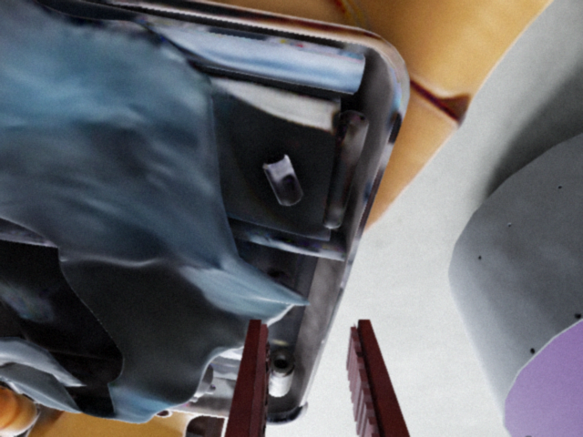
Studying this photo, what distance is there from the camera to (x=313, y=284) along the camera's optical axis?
9.23 inches

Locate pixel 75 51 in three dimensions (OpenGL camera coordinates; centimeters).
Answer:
(-7.2, 5.6, -11.3)

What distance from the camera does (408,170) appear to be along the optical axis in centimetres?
18.7

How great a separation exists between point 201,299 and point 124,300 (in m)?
0.052

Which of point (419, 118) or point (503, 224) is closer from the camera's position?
point (419, 118)

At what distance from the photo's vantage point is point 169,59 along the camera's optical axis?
13.5cm

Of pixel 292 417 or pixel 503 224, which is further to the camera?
pixel 503 224

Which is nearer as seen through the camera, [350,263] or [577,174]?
[350,263]

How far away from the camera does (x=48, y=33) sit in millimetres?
105

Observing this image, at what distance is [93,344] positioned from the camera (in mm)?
292

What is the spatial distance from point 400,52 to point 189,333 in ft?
0.652

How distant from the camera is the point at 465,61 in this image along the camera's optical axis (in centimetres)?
15.7

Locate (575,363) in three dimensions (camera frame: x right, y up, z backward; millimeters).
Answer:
(338, -173, -407)

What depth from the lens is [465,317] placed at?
596mm

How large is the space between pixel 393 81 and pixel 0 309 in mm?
330

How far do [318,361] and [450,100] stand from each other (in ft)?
0.606

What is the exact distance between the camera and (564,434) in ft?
1.644
